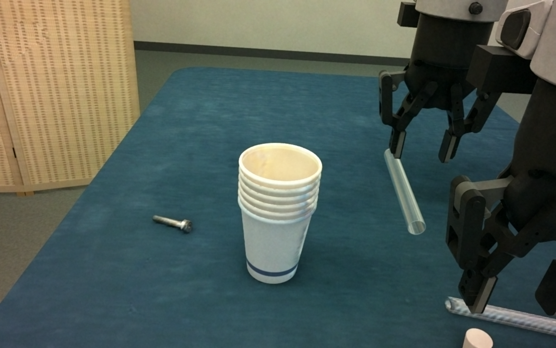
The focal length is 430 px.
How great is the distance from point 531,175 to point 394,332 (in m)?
0.20

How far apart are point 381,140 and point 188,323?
1.600 ft

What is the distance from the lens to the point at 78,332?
35.7cm

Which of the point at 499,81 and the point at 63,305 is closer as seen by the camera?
the point at 499,81

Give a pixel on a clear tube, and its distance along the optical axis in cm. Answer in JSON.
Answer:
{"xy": [412, 215], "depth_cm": 50.9}

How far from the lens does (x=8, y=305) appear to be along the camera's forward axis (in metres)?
0.38

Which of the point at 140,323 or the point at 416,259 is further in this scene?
the point at 416,259

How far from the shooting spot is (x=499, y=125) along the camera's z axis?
2.768 feet

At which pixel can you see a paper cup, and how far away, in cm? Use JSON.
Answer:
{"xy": [273, 160], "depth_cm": 41.9}

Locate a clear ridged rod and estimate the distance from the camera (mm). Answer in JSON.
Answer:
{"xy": [546, 327], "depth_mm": 385}

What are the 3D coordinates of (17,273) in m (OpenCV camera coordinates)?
(-0.864, 0.329, 1.409)

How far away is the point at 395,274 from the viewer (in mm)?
447

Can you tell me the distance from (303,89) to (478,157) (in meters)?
0.40

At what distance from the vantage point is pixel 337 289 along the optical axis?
16.59 inches

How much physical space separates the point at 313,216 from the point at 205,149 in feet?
0.74

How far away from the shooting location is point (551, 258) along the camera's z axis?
49.0 centimetres

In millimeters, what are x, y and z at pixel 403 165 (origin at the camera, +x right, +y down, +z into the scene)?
(196, -13, 665)

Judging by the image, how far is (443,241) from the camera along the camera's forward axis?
1.648 ft

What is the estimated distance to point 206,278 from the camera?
422mm

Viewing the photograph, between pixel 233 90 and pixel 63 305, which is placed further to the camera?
pixel 233 90
